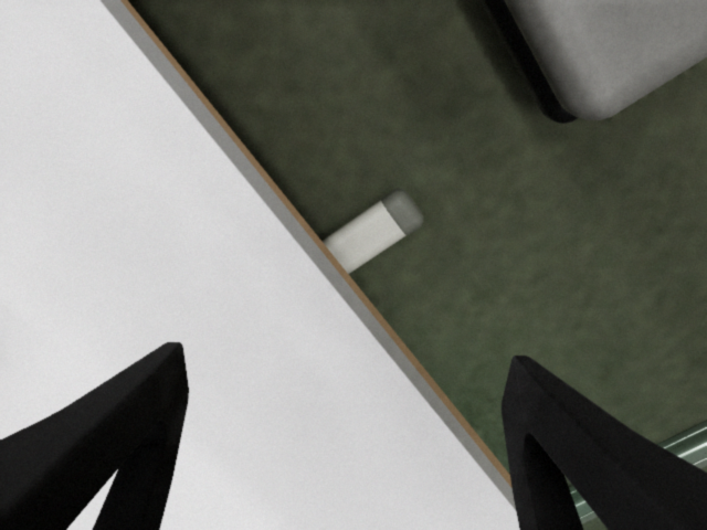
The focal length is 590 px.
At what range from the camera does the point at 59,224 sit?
21.5cm

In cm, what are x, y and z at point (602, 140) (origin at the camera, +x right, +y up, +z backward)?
(33.7, 16.8, -79.8)

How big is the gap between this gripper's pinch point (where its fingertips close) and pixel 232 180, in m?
0.11

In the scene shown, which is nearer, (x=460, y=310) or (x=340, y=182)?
(x=340, y=182)

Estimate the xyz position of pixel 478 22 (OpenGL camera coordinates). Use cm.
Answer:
(15.7, 30.4, -73.9)

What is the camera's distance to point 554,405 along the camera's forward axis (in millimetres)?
91

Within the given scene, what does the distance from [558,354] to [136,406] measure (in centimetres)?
92.4

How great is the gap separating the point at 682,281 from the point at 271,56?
2.214 ft

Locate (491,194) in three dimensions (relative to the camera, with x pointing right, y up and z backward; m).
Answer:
(0.193, 0.098, -0.828)

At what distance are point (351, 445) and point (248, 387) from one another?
5.2cm

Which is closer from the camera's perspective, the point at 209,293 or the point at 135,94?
the point at 135,94

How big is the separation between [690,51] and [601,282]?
392mm

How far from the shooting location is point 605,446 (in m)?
0.08

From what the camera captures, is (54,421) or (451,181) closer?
(54,421)

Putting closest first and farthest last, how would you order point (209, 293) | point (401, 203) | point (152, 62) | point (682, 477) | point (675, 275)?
point (682, 477) < point (152, 62) < point (209, 293) < point (401, 203) < point (675, 275)

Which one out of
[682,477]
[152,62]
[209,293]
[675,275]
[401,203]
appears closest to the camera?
[682,477]

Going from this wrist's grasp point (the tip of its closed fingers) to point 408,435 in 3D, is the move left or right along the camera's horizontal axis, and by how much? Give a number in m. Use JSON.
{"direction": "right", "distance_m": 0.025}

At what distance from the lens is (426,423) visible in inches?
9.87

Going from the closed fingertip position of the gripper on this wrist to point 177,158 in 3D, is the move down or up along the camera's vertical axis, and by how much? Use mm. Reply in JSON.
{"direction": "up", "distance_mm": 58}

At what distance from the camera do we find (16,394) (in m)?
0.24

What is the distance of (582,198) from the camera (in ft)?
2.72

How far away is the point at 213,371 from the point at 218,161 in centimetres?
8.7

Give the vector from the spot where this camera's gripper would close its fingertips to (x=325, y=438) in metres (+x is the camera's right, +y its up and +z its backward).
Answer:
(-0.011, -0.054, -0.138)

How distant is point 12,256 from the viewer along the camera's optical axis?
8.67 inches

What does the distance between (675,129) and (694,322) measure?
0.31 meters

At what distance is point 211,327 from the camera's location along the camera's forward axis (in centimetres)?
23.2

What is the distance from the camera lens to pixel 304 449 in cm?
25.6
